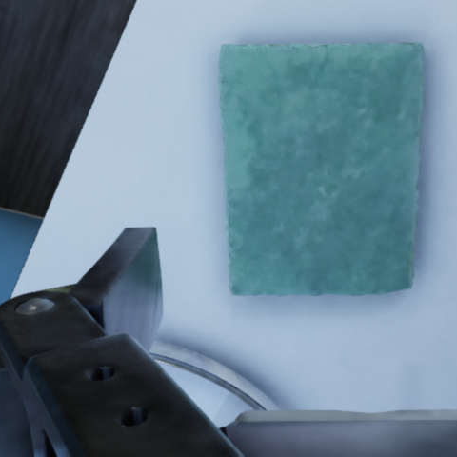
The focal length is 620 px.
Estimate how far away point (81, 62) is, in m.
0.80
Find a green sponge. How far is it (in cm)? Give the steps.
Position in the image: (328, 216)
Edge pixels: (320, 43), (320, 294)
Span in the image = 294 − 43 = 251 px
True span ≈ 7.9 cm
Distance from the camera = focal length × true span ÷ span in the image = 620 × 7.9 ÷ 251 = 19.5 cm
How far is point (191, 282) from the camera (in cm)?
22.3
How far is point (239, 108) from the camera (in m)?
0.18
